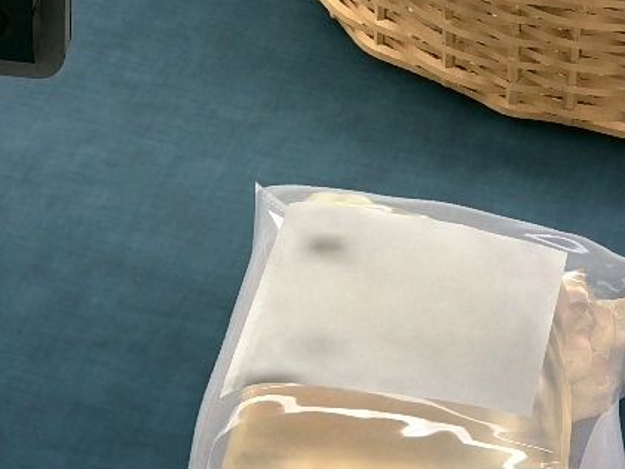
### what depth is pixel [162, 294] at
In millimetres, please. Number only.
595

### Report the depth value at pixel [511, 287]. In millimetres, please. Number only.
540

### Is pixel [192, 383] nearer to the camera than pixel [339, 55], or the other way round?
pixel [192, 383]

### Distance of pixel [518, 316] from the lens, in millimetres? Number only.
532

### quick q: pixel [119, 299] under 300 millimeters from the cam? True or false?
False.

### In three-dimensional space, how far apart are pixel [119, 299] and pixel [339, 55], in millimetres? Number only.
112

